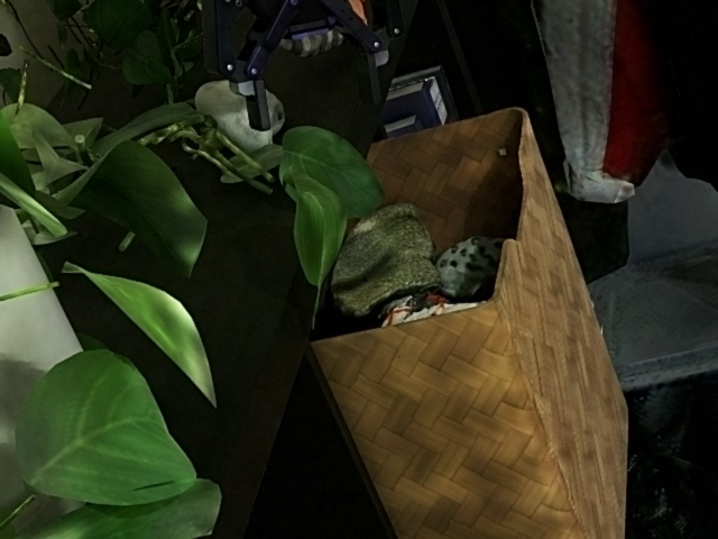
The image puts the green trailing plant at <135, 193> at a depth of 3 feet.
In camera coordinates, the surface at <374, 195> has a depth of 4 feet.
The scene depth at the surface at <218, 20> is 3 feet.
